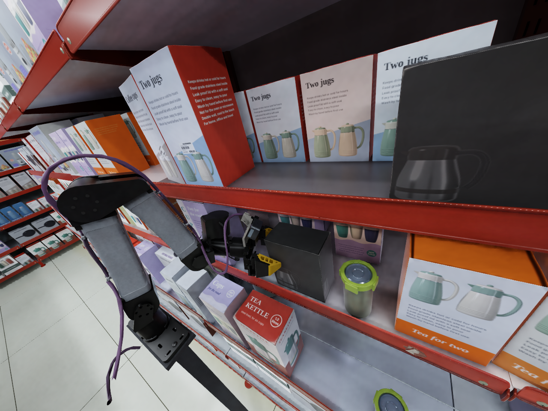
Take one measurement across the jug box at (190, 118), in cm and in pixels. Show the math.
Actual size ≈ 19.3 cm
Opposite edges: (161, 133), (234, 97)
Size in pixels = √((234 − 161)² + (133 − 97)²) = 81 px
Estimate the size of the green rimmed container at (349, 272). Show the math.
Actual size ≈ 13.4 cm
Opposite edges: (356, 259), (365, 317)
Size in pixels = √((365 − 356)² + (317 − 259)²) = 59 px
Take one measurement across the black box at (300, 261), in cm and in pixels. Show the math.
Actual size ≈ 17.2 cm
Opposite edges: (268, 255), (333, 268)
Size in pixels = √((333 − 268)² + (268 − 255)²) = 66 px
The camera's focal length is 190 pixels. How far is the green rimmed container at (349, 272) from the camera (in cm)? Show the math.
Distance from the camera = focal length × actual size / size in pixels = 190 × 13.4 / 59 = 43.2 cm
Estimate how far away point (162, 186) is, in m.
0.54
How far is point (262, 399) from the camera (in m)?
1.18
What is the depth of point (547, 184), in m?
0.19
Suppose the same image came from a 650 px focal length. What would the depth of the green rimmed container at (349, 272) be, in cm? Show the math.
Distance from the camera = focal length × actual size / size in pixels = 650 × 13.4 / 59 = 147.6 cm
